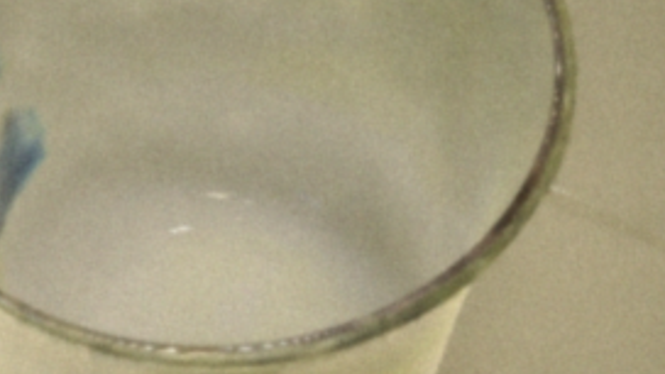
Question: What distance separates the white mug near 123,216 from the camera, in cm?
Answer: Somewhere near 26.9 cm.

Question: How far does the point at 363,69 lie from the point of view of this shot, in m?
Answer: Maybe 0.235 m.

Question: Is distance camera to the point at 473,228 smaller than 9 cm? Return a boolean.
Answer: false

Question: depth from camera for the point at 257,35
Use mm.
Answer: Somewhere near 240 mm.

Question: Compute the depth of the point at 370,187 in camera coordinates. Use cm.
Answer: About 25.9 cm from the camera.

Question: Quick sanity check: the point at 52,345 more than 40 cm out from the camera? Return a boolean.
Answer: false

